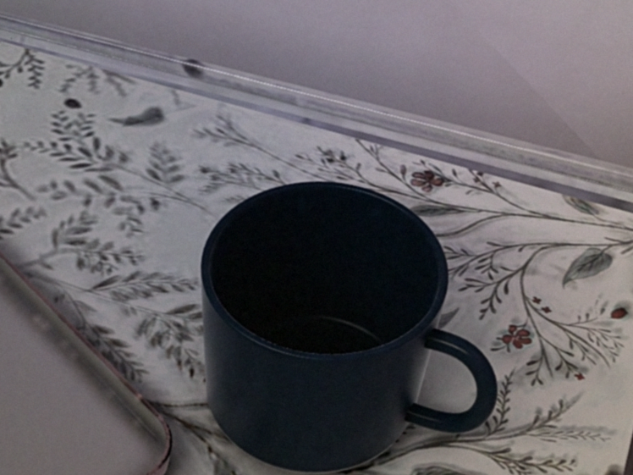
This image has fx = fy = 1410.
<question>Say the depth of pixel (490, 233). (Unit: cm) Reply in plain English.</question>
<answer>I'd estimate 69.4 cm.</answer>
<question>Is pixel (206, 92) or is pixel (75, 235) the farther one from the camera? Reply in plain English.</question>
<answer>Pixel (206, 92) sits farther back.</answer>
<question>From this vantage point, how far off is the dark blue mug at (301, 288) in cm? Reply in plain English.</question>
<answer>62.9 cm from the camera.</answer>
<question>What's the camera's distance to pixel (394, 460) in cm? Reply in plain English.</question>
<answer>It's roughly 59.2 cm from the lens.</answer>
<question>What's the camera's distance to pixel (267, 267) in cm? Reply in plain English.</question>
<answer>The camera is 61.3 cm from pixel (267, 267).</answer>
